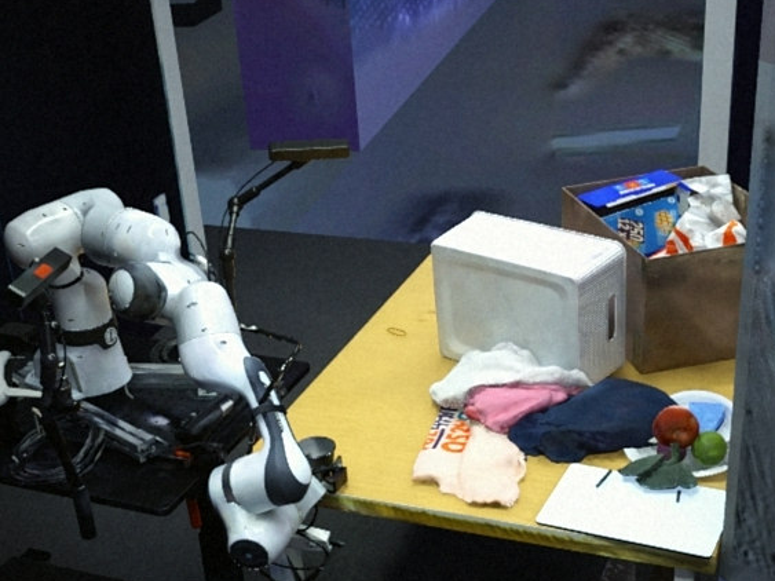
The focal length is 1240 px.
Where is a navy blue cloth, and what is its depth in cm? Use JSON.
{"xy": [591, 412], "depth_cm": 236.2}
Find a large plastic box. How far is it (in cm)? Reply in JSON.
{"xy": [562, 310], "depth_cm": 245.4}
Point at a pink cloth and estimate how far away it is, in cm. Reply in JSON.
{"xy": [492, 402], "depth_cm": 241.3}
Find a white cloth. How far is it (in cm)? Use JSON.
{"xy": [518, 362], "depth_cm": 249.5}
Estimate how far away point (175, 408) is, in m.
2.557
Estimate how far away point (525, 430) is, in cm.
236.0
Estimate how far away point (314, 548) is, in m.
2.243
